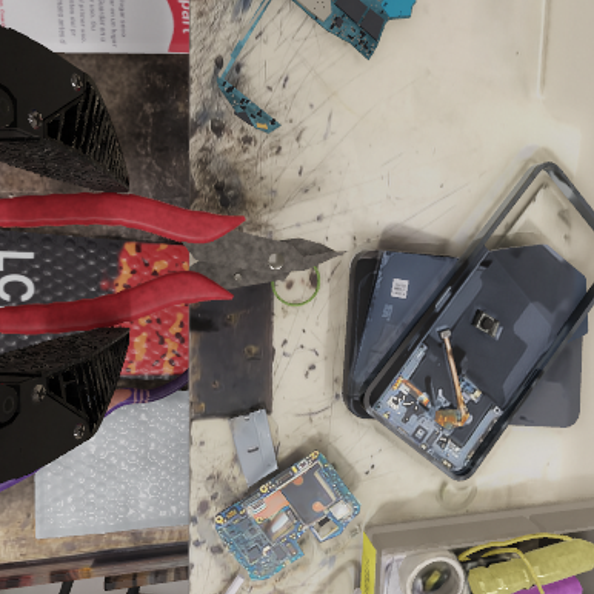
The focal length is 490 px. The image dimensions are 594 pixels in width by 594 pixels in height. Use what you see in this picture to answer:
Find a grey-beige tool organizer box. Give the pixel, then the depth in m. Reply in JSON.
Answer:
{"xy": [374, 556], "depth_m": 0.272}

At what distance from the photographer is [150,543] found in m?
0.352

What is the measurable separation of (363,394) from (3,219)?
0.183 m

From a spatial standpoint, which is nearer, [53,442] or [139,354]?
[53,442]

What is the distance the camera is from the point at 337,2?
0.801 ft

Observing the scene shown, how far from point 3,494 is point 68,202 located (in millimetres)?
241

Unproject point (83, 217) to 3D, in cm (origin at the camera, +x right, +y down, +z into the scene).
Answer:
(-8.1, -3.0, 18.6)

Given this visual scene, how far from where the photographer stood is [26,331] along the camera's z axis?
0.613ft

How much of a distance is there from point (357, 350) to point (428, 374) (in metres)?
0.043

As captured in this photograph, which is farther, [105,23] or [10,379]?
[105,23]

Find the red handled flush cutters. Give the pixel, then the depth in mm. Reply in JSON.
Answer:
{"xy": [277, 259], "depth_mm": 207}

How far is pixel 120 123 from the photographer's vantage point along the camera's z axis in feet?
1.021

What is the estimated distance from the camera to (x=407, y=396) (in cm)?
27.0

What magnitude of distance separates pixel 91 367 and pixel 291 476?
5.85 inches

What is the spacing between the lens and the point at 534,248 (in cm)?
28.1

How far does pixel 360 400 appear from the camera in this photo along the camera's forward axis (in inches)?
10.38

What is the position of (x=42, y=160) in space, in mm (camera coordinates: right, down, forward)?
(-76, -41, 144)

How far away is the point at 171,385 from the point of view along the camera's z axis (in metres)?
0.329

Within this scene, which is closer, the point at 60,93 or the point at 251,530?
the point at 60,93
